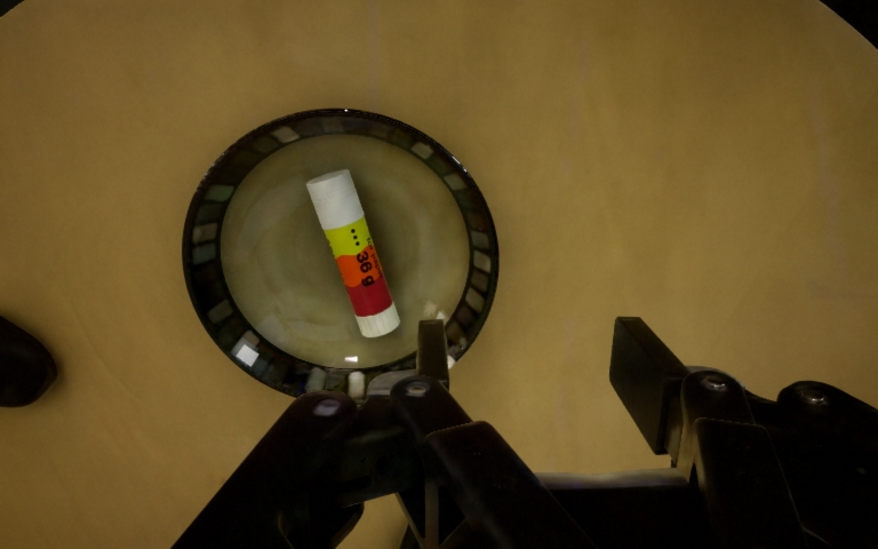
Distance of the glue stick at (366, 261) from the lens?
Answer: about 38.3 cm
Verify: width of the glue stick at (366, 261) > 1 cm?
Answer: yep
